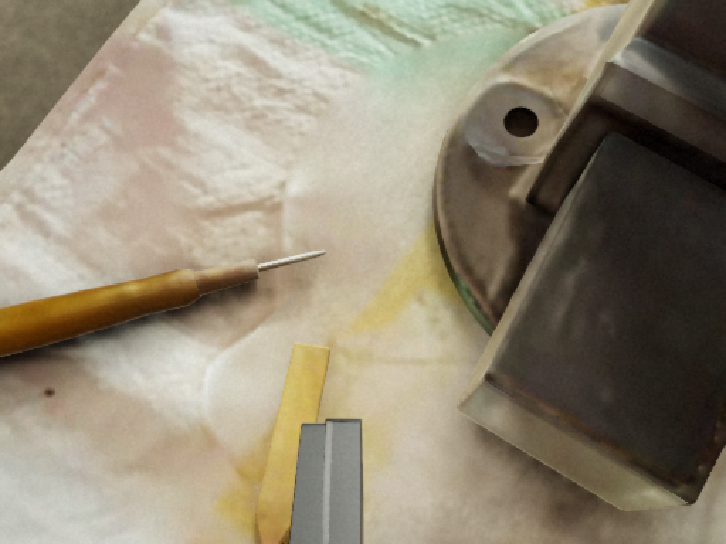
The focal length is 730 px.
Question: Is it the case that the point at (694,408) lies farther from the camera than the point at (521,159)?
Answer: no

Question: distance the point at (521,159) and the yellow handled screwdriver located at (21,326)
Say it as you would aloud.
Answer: seven inches

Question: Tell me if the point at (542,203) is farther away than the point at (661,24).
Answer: yes

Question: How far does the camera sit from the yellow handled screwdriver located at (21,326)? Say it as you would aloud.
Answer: ten inches

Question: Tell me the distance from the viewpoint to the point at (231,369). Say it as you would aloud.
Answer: ten inches

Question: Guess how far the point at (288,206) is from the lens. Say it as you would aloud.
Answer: eleven inches

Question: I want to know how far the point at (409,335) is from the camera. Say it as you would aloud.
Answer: ten inches

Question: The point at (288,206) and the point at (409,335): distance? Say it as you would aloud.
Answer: three inches

